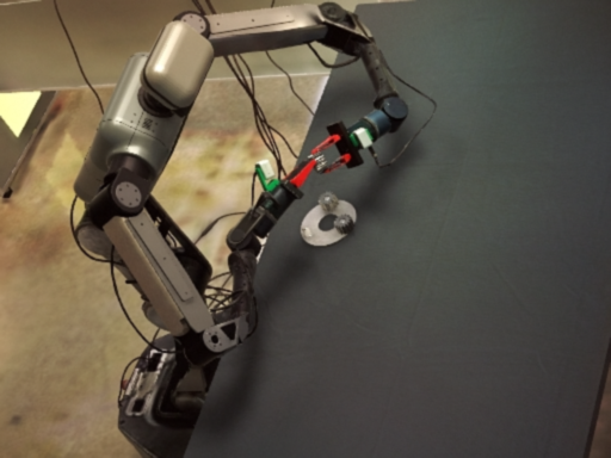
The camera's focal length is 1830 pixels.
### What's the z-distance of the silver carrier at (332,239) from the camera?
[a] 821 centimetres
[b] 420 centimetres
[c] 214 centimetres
[b] 420 centimetres

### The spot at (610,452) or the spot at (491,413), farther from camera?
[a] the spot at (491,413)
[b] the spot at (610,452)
[b] the spot at (610,452)

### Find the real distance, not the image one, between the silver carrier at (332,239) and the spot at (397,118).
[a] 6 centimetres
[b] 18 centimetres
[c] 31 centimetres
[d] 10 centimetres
[c] 31 centimetres

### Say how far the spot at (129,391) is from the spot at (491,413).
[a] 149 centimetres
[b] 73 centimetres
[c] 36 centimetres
[a] 149 centimetres

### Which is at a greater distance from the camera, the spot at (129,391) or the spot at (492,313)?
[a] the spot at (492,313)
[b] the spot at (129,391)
[b] the spot at (129,391)

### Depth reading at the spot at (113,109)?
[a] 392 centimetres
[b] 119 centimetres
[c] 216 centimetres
[a] 392 centimetres

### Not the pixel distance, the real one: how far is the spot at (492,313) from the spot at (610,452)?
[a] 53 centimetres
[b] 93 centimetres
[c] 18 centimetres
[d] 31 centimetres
[b] 93 centimetres

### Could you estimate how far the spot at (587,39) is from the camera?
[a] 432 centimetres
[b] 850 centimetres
[a] 432 centimetres

